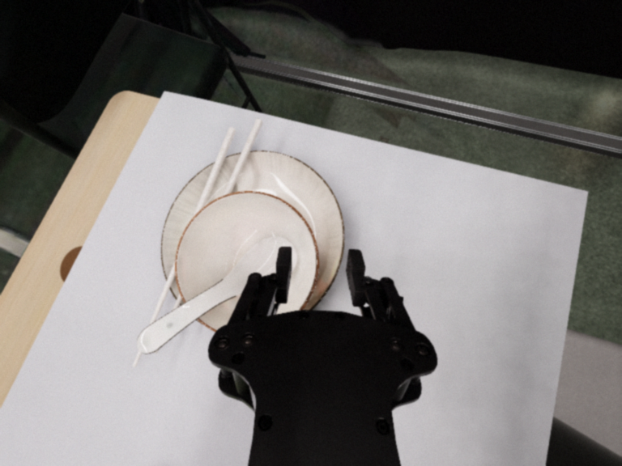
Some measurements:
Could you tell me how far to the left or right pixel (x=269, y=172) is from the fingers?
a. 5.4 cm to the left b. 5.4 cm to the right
a
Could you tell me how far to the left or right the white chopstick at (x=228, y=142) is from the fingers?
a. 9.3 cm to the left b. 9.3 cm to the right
a
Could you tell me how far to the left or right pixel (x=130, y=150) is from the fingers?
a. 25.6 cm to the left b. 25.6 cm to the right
a
